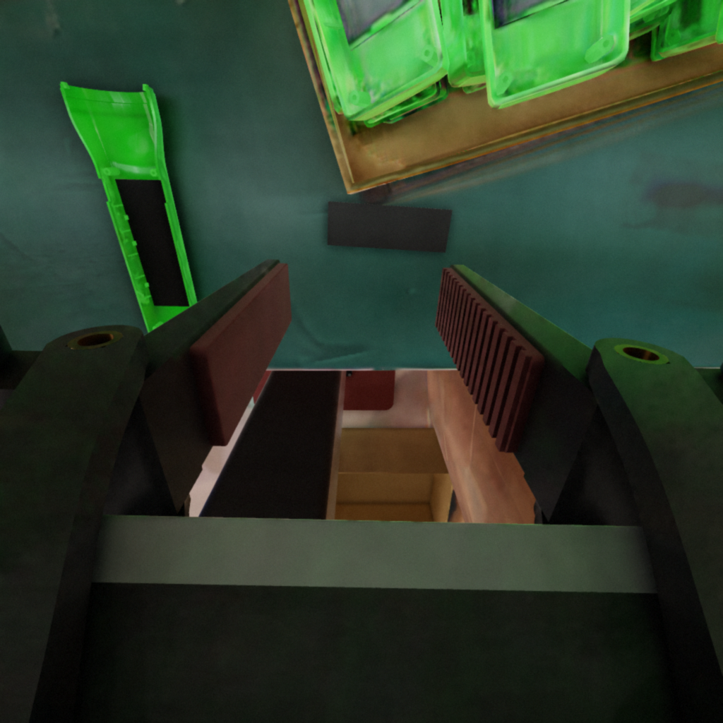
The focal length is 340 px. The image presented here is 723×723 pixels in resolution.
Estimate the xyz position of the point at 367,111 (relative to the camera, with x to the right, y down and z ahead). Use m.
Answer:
(0.002, -0.097, 0.134)

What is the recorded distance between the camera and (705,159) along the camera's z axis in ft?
0.81

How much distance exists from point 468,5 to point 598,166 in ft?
0.55

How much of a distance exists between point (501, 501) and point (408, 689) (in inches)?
22.27

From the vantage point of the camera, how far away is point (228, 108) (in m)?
0.23

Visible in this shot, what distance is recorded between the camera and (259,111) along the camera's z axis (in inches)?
9.13

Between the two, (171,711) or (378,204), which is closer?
(171,711)

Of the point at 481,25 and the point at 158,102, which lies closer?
the point at 481,25

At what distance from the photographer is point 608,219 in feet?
0.86

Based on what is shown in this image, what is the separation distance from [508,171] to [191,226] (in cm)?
24.0

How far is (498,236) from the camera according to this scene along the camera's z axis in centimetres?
26.8

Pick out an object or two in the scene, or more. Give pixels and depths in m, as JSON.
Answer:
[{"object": "green housing", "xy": [118, 128], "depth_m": 0.231}, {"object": "black panel", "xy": [391, 233], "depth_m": 0.263}]

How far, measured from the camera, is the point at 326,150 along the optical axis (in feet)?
0.80

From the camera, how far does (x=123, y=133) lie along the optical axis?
23.3 centimetres

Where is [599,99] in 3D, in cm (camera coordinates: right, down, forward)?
(14.6, -16.1, 21.0)

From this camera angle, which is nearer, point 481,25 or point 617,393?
point 617,393

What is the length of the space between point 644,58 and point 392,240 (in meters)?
0.18

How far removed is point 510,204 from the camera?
0.26m
